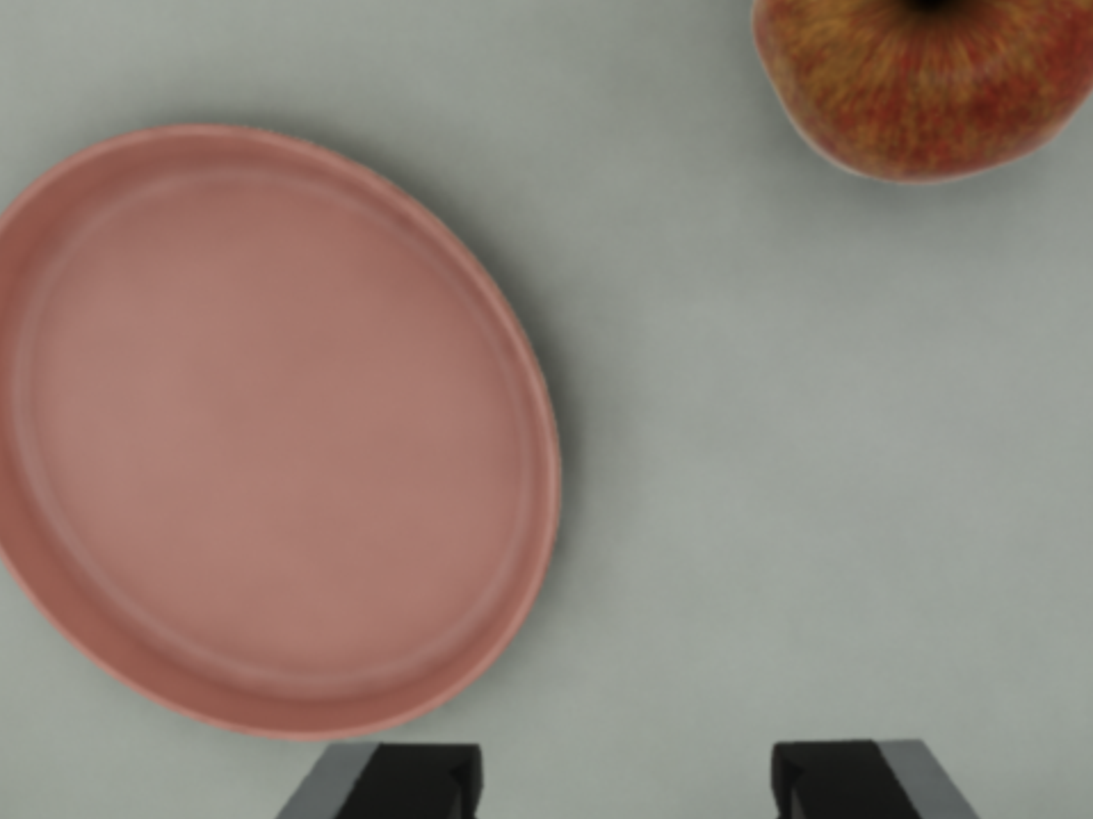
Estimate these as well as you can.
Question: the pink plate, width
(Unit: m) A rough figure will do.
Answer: about 0.20 m

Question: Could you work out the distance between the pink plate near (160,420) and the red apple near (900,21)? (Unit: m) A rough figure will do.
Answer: about 0.25 m

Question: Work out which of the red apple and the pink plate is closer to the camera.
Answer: the red apple

